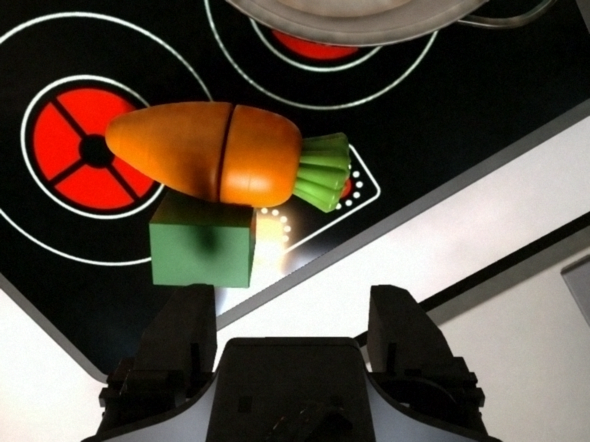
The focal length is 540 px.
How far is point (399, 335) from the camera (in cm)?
14.7
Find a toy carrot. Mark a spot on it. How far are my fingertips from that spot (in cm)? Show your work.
Where the fingertips would meet: pixel (292, 312), depth ≈ 18.3 cm
Toy carrot: pixel (187, 135), depth ≈ 18.6 cm
Forward = object depth − fingertip depth = 18.6 − 18.3 = 0.3 cm
Right of the fingertips ≈ -3.6 cm
Down from the fingertips ≈ -6.0 cm
Total distance = √(forward² + right² + down²) = √(0.3² + (-3.6)² + (-6.0)²) = 7.0 cm
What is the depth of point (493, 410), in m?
0.443
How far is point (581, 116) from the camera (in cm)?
21.8
